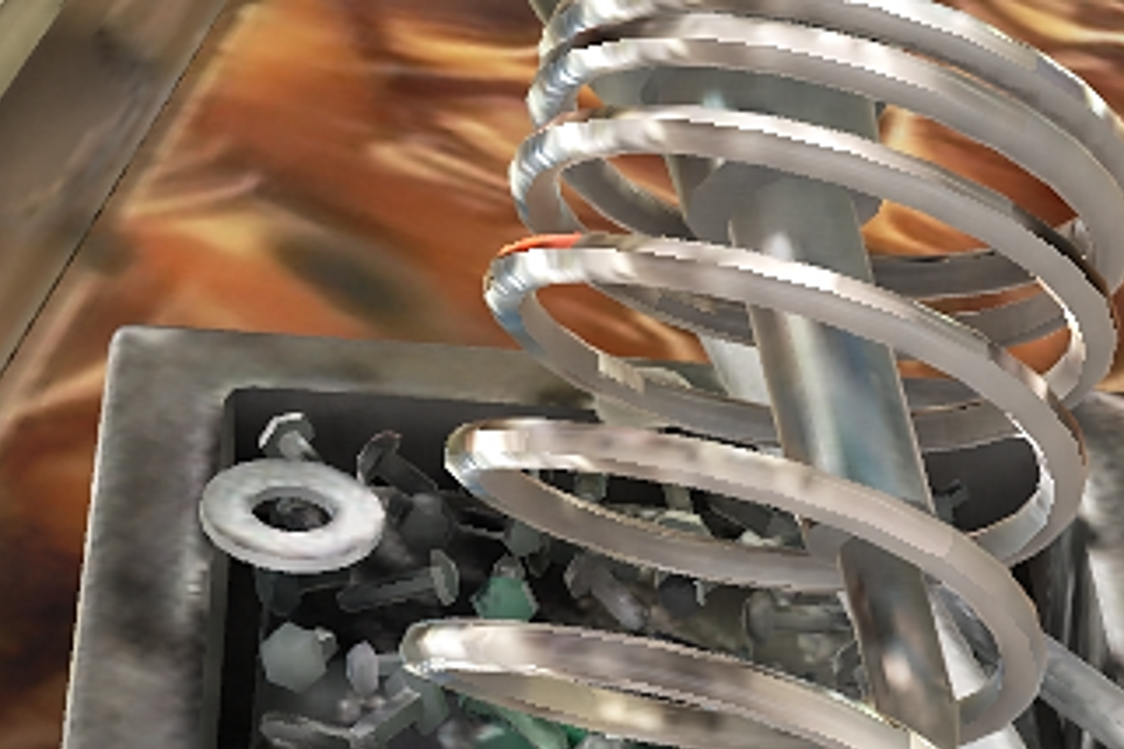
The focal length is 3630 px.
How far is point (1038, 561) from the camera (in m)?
0.28
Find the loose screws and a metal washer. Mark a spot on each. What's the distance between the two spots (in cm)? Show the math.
Loose screws: at (432, 516), depth ≈ 25.9 cm
Metal washer: at (271, 544), depth ≈ 24.6 cm
Gap across the image ≈ 1.0 cm
Depth gap = 25.9 − 24.6 = 1.3 cm
Distance = √(gap across the image² + depth gap²) = √(1.0² + 1.3²) = 1.6 cm
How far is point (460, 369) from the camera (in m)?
0.28
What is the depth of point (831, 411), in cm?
18.8
